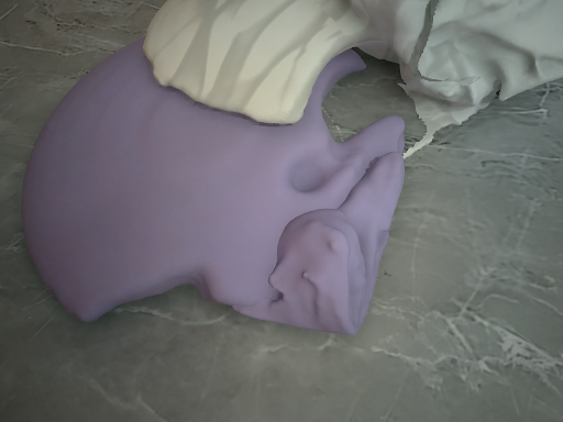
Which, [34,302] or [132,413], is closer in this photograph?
[132,413]

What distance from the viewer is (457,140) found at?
12.51 inches

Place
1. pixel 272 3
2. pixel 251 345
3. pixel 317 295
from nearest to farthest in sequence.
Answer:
pixel 317 295
pixel 251 345
pixel 272 3

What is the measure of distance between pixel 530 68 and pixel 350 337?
180 millimetres

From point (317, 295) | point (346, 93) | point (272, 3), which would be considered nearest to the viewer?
point (317, 295)

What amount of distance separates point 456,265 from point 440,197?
4.2 centimetres

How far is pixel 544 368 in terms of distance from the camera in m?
0.251

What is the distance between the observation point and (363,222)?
0.906 feet

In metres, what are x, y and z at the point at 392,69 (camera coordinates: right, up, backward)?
(0.074, 0.094, -0.349)

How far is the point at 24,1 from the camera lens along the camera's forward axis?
16.70 inches

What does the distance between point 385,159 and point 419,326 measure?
92 mm

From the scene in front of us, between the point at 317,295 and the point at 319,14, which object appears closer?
the point at 317,295

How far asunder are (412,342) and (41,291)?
0.209 metres

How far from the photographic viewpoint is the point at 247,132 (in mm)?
287

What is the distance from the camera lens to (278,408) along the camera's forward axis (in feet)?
0.840

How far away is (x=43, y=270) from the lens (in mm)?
290

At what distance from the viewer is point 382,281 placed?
0.281 metres

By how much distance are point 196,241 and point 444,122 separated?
0.557 ft

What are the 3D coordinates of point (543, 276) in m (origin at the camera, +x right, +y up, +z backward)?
(0.137, -0.034, -0.273)

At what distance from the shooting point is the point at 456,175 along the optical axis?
0.306m

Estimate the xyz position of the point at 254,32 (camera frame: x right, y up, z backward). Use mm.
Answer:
(-15, 99, -290)

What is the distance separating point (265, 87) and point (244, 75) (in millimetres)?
14

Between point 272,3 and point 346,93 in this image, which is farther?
point 346,93
